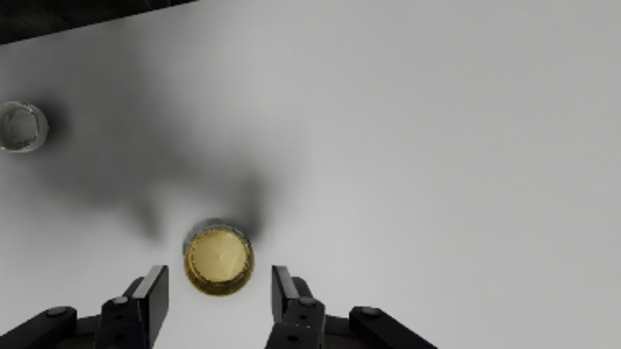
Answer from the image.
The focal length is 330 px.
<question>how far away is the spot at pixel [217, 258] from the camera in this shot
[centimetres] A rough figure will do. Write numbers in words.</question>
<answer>nineteen centimetres</answer>
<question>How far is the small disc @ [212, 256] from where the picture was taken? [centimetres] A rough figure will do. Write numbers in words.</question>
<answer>nineteen centimetres</answer>
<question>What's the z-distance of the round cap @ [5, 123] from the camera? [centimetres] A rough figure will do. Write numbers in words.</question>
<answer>fifteen centimetres</answer>
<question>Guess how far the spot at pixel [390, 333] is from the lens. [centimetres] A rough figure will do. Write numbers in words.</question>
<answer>ten centimetres</answer>
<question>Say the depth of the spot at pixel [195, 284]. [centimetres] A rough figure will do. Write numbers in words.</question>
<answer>eighteen centimetres</answer>
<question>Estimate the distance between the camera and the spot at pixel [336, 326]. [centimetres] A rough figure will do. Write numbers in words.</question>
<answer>eleven centimetres</answer>
